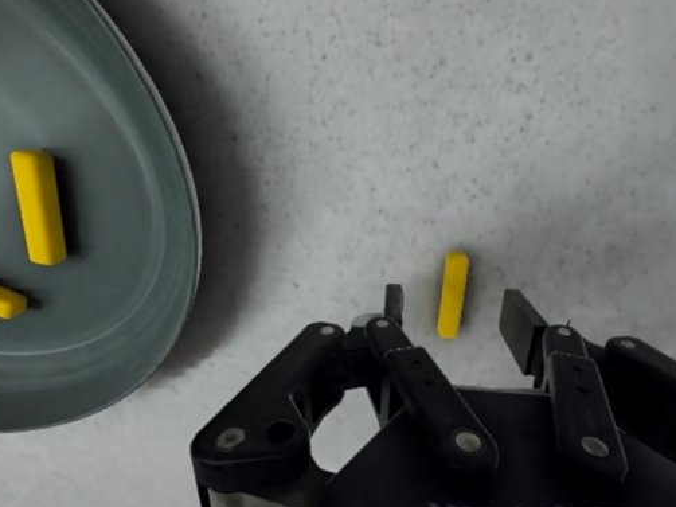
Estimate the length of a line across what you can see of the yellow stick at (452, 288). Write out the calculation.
Real span ≈ 5.2 cm
Opposite edges: (446, 337), (458, 251)
Apparent span = sqrt((458 - 446)^2 + (337 - 251)^2) = 87 px
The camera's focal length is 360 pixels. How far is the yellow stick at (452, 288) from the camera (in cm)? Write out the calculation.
Depth = focal length * real span / apparent span = 360 * 5.2 / 87 = 21.5 cm
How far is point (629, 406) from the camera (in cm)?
12.3
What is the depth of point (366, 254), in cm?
20.0
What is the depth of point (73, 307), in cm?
19.8
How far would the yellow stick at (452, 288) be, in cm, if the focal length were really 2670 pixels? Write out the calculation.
Depth = focal length * real span / apparent span = 2670 * 5.2 / 87 = 159.6 cm
